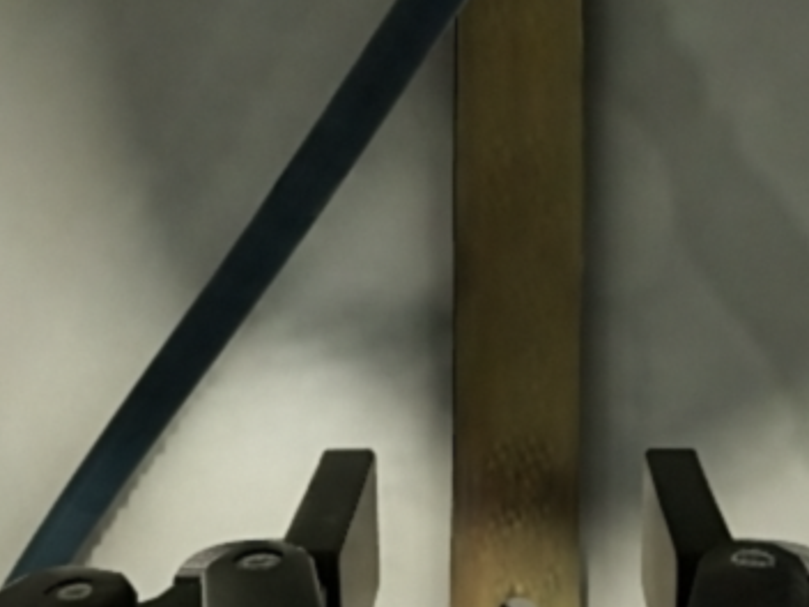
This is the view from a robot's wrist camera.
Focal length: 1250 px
With respect to the gripper tips, the lateral displacement of the blue cable at [205, 341] is 5 cm left.
Aiming the tool tip at the wooden spatula at [541, 141] without moving forward requires 1 cm right and 5 cm up.
Along the gripper's pointing direction, the wooden spatula at [541, 141] lies ahead of the fingertips by 5 cm.
The gripper-frame move from the fingertips to the point at [492, 325] is 0 cm left, 2 cm up and 5 cm forward.
